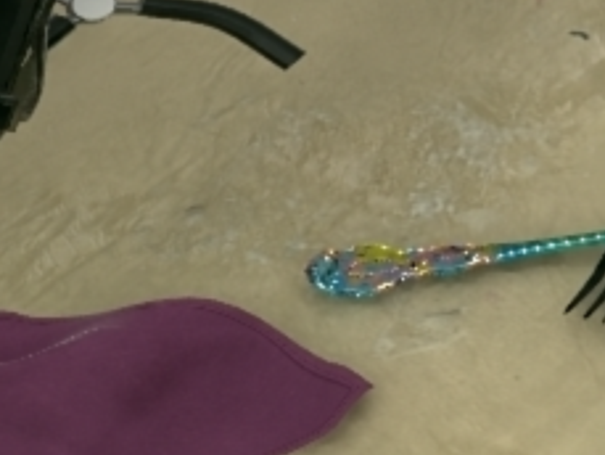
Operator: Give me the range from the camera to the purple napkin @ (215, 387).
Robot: The purple napkin @ (215, 387) sits about 1.56 metres away.
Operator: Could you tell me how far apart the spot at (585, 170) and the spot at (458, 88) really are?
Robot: About 0.06 metres.
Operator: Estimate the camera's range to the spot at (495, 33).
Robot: Roughly 1.68 metres from the viewpoint.
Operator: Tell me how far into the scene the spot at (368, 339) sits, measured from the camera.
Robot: 1.58 metres from the camera.
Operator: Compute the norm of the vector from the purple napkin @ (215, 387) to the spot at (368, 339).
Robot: Straight line: 0.06 metres.
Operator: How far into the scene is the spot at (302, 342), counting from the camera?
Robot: The depth is 1.58 metres.
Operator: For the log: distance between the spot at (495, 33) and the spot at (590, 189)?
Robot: Looks like 0.09 metres.
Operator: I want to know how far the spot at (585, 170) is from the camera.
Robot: The camera is 1.63 metres from the spot at (585, 170).
